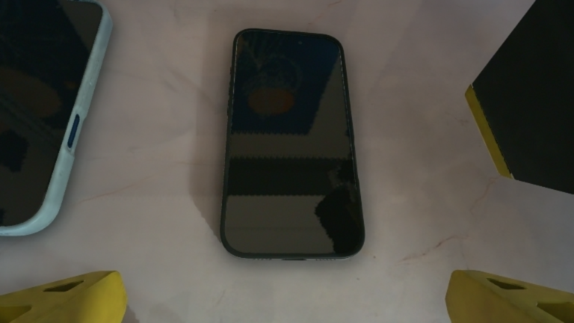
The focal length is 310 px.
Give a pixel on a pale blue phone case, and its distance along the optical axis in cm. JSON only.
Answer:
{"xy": [32, 227], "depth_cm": 14.1}

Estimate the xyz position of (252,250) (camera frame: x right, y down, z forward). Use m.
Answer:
(-0.016, 0.043, 0.147)

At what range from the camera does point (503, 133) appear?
0.103 metres

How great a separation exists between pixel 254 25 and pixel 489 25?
0.198 meters

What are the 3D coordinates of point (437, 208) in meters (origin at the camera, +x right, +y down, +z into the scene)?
(0.089, 0.027, 0.181)

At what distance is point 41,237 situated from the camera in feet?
0.481

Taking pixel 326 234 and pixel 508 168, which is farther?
pixel 326 234

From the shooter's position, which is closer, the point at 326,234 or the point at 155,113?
the point at 326,234

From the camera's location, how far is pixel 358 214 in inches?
6.37

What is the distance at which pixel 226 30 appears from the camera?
0.715ft

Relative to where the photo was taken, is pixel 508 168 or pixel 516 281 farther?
pixel 508 168

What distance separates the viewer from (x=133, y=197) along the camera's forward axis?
160mm

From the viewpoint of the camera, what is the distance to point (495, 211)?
0.606ft

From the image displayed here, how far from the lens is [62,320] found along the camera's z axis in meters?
0.065

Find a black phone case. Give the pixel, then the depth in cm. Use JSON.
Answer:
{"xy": [291, 256], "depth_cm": 14.8}

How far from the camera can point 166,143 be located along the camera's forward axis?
175 mm

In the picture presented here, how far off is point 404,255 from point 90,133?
18.6cm

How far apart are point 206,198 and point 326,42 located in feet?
0.433

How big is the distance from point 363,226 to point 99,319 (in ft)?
0.391
